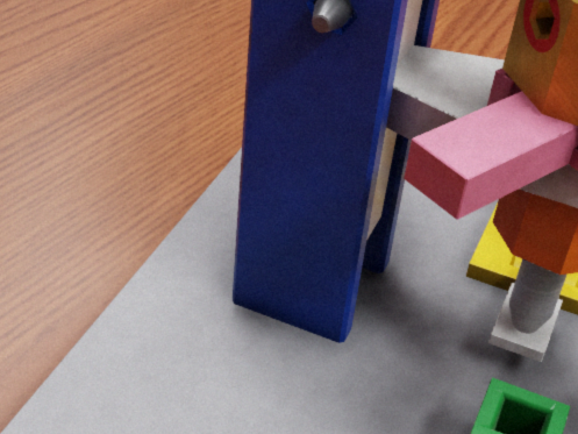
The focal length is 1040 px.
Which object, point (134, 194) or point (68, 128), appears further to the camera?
point (68, 128)

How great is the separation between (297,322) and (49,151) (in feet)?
0.41

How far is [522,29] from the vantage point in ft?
0.73

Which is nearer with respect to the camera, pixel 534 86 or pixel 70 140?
pixel 534 86

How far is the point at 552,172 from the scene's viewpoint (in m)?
0.23

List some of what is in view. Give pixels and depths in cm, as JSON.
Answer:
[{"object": "pin", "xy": [329, 9], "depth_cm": 22.5}]

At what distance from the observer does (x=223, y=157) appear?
37.3 cm

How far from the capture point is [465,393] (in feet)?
0.92

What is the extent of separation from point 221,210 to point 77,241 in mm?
47

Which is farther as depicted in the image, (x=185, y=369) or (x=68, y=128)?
(x=68, y=128)

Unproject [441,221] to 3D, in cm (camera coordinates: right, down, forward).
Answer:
(4.9, 0.2, 33.5)

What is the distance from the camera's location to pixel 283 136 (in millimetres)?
256

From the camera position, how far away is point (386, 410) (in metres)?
0.27

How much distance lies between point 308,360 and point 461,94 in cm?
8.6

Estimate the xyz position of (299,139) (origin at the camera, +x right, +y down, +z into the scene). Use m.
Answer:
(0.003, -0.019, 0.255)

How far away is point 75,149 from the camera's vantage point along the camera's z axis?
14.54 inches

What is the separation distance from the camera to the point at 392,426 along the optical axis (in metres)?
0.27
